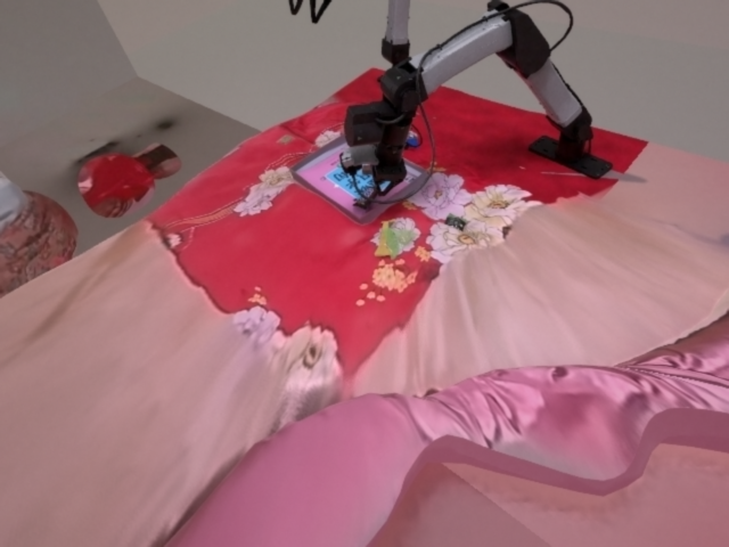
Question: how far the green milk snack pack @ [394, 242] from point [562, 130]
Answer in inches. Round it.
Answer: Approx. 18 inches

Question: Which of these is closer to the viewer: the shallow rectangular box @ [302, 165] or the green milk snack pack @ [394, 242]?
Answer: The green milk snack pack

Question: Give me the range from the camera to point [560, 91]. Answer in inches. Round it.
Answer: Approx. 37 inches

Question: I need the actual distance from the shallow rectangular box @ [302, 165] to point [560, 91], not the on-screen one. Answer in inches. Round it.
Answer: Approx. 27 inches

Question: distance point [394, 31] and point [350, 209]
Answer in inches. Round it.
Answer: Approx. 24 inches

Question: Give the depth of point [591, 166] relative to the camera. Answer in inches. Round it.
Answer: Approx. 42 inches

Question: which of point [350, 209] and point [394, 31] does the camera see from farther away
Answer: Point [394, 31]

